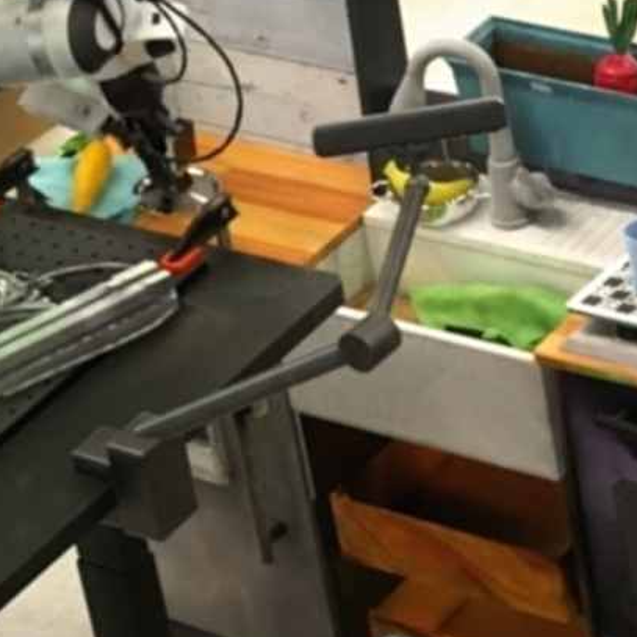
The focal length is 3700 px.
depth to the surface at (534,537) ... 4.01 metres.
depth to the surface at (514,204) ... 3.87 metres.
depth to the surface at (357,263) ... 3.98 metres.
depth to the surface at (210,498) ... 4.13 metres.
